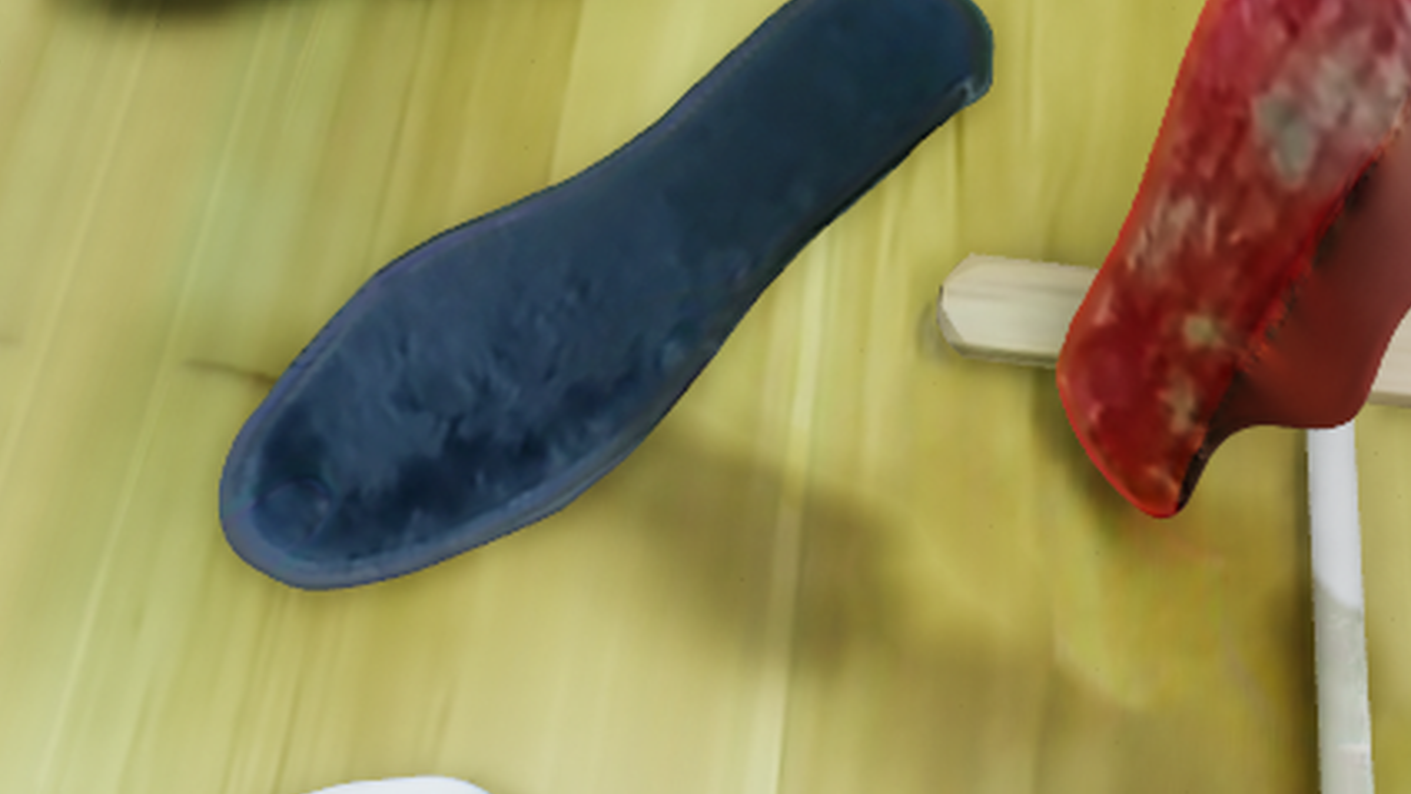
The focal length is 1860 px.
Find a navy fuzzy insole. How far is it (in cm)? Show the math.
Position in the image: (615, 333)
Edge pixels: (229, 548), (994, 43)
Size in the image = sqrt((994 - 229)^2 + (548 - 43)^2) = 917 px
Real size ≈ 25.5 cm
Distance = focal length * real size / size in the image = 1860 * 25.5 / 917 = 51.7 cm
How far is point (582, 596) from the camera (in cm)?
46.9
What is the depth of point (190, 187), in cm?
51.0
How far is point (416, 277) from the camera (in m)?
0.50
